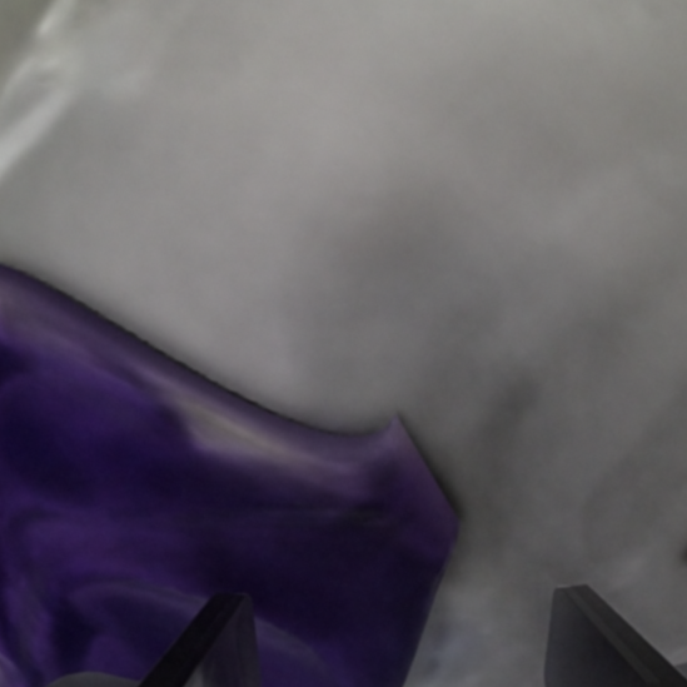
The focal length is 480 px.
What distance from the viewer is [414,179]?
7.2 centimetres

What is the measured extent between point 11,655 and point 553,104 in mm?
200

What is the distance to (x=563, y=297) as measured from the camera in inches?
2.88

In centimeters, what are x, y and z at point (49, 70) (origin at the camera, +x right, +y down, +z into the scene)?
(-6.0, -5.5, 7.3)

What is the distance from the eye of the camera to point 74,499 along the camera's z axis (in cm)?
8.3

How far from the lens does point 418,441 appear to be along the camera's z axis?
81 mm

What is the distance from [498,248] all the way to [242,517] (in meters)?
0.064

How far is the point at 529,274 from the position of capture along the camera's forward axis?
73 mm

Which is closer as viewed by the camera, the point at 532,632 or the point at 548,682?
the point at 548,682

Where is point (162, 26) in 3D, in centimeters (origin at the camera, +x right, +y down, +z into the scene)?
(-3.4, -5.8, 6.9)

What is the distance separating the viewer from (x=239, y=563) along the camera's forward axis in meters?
0.083

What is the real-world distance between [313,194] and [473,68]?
34 millimetres

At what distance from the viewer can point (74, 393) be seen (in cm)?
7.8

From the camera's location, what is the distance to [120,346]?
77 mm

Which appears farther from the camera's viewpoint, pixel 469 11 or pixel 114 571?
pixel 114 571

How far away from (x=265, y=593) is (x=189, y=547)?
0.017 metres

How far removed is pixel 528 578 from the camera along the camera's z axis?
85mm

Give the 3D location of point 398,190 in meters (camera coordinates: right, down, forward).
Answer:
(0.008, -0.024, 0.072)

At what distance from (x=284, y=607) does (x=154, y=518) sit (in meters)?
0.031

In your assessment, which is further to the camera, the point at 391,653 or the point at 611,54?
the point at 391,653
